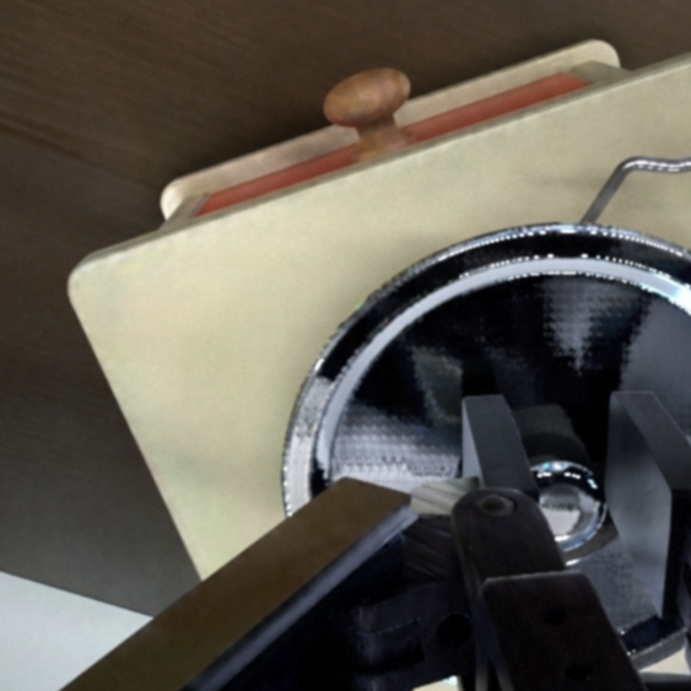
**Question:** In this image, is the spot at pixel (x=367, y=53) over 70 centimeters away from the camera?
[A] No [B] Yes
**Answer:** [A] No

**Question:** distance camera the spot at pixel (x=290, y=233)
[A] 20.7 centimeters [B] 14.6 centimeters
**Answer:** [A] 20.7 centimeters

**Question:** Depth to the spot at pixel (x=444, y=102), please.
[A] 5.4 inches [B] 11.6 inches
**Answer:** [B] 11.6 inches

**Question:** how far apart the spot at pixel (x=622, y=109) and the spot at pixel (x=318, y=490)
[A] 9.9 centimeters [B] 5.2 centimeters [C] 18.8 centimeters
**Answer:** [A] 9.9 centimeters

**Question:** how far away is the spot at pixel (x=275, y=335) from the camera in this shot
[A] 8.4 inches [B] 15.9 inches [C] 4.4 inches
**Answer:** [A] 8.4 inches

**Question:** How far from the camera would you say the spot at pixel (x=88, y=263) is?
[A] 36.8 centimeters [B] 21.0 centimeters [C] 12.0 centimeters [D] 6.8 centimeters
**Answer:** [B] 21.0 centimeters

